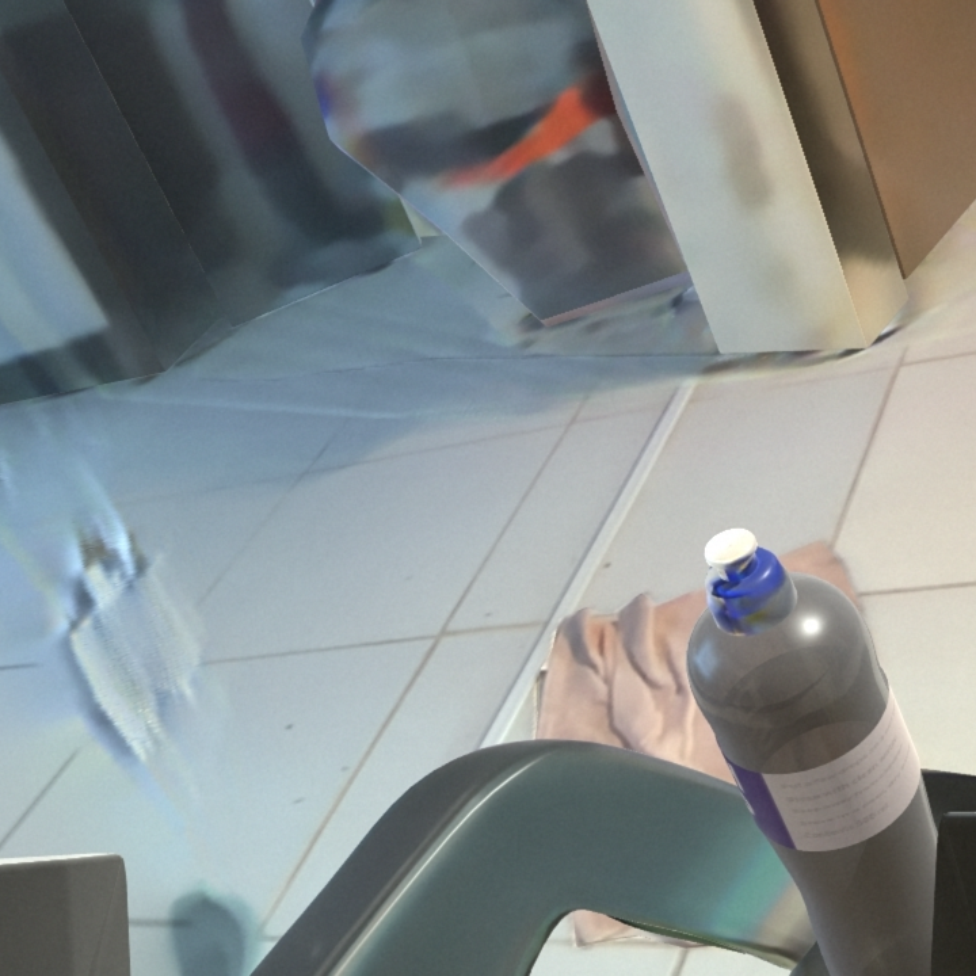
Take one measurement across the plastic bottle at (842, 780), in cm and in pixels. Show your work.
True span ≈ 5.6 cm
Edge pixels: (752, 818), (916, 750)
Span in pixels = √((916 - 752)² + (818 - 750)²) = 178 px
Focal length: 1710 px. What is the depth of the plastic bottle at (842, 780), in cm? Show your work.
Depth = focal length × true span / span in pixels = 1710 × 5.6 / 178 = 53.8 cm
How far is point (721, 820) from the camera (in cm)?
66.9
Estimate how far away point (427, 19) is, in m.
2.029
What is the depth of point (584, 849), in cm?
63.0
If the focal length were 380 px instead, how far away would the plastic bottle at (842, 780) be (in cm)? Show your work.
Depth = focal length × true span / span in pixels = 380 × 5.6 / 178 = 12.0 cm
